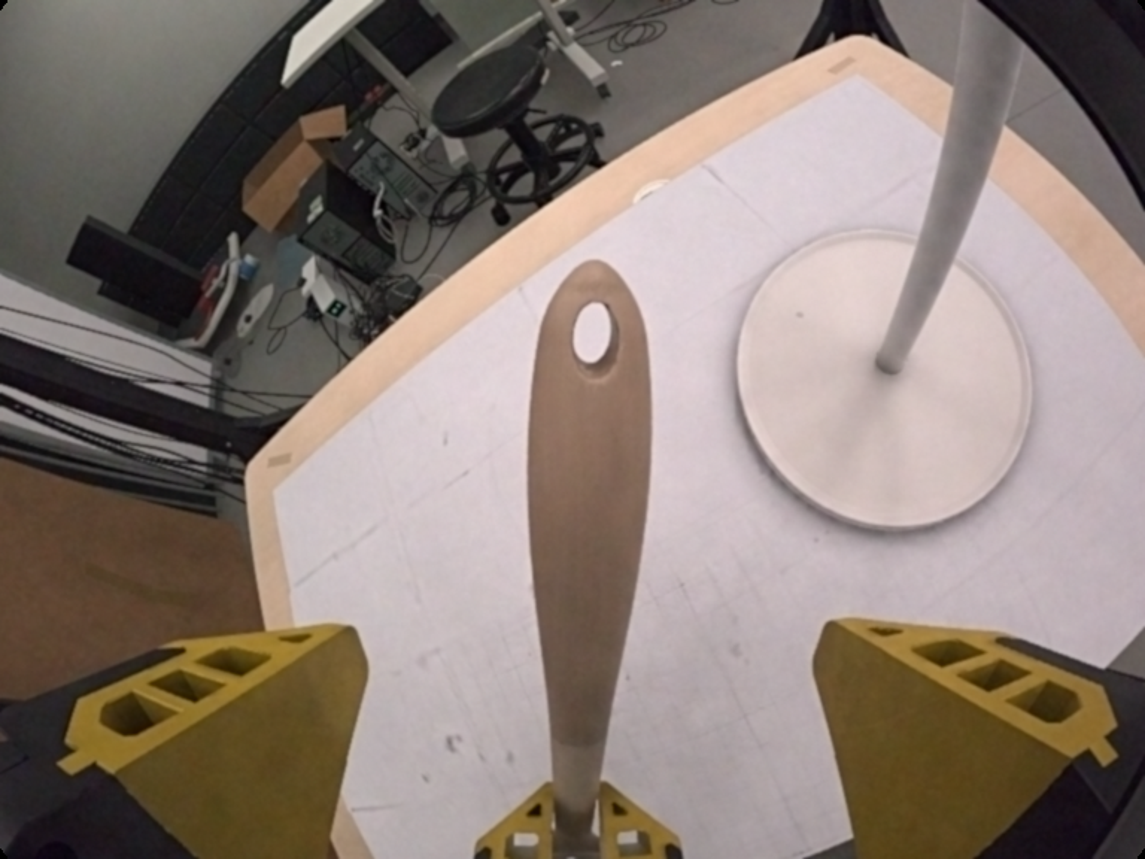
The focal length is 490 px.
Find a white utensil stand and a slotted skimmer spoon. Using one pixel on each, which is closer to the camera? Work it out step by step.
White utensil stand: pixel (932, 379), depth ≈ 24.8 cm
Slotted skimmer spoon: pixel (589, 470), depth ≈ 8.9 cm
Depths: 8.9 < 24.8
Closer to the camera: slotted skimmer spoon
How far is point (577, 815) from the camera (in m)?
0.14
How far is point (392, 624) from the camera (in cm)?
38.9
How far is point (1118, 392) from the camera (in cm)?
18.5
